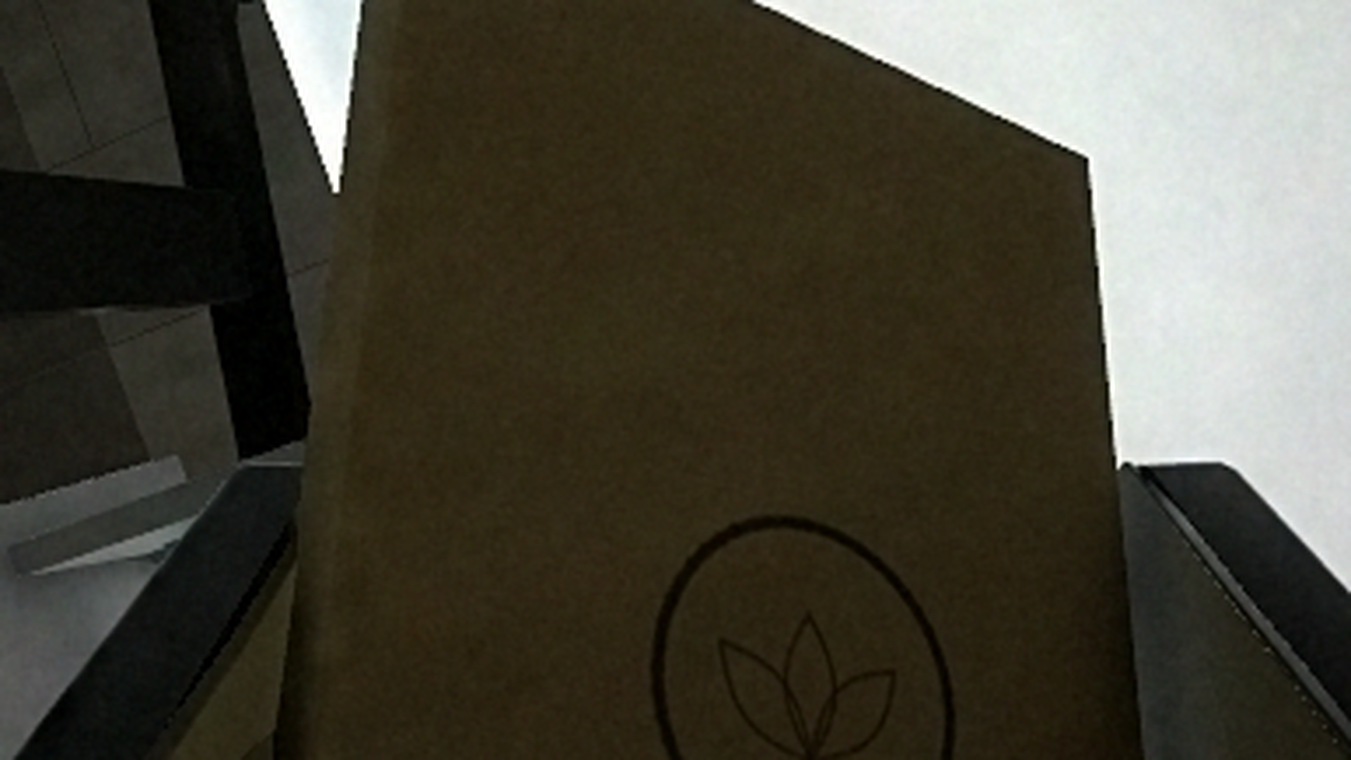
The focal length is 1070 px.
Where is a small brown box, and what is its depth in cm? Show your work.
Location: (806, 372)
Endpoints: (301, 486), (1119, 486)
Span in the image = 1119 − 301 = 818 px
True span ≈ 4.8 cm
Distance = focal length × true span / span in the image = 1070 × 4.8 / 818 = 6.3 cm
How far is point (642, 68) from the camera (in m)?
0.060
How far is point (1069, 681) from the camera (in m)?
0.063
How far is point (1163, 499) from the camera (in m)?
0.065
